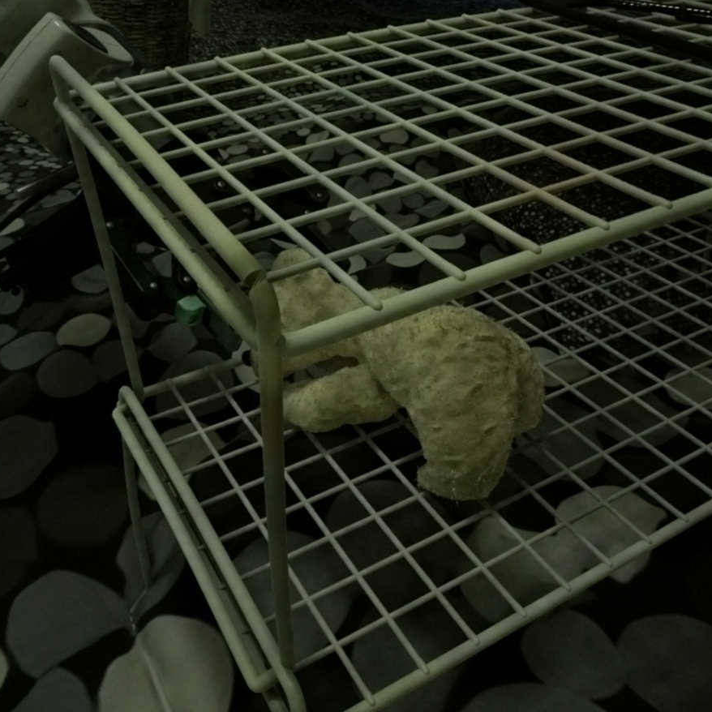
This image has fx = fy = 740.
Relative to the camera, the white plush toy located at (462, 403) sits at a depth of 35 cm.
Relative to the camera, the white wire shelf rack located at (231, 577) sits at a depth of 33 cm.
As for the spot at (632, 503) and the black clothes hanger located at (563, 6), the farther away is the spot at (632, 503).
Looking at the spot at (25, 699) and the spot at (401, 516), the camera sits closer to the spot at (25, 699).
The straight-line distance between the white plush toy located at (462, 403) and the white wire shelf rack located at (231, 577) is 13 cm.
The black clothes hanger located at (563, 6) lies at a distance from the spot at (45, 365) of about 52 cm.
